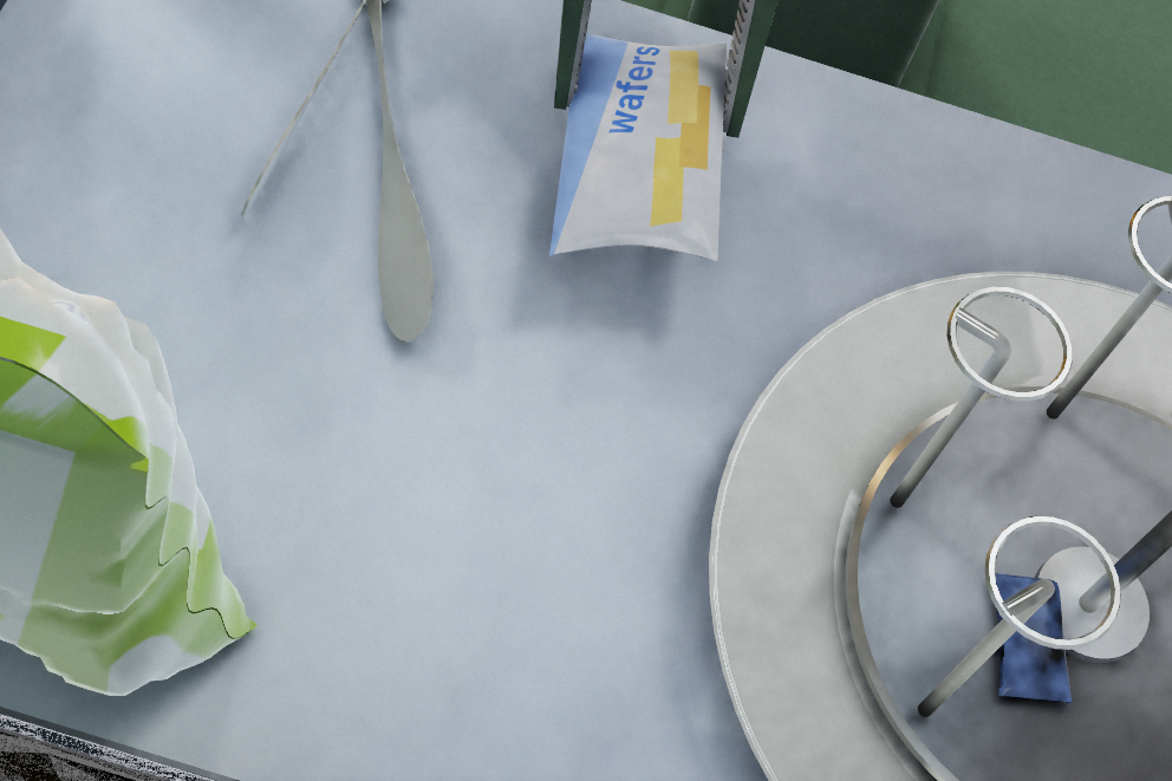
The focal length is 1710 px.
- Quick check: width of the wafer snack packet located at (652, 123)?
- 6.2cm
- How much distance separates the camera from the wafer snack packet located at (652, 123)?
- 66.3cm
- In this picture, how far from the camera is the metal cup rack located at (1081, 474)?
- 63.6cm
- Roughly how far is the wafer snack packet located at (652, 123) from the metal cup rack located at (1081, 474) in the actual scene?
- 21.0cm
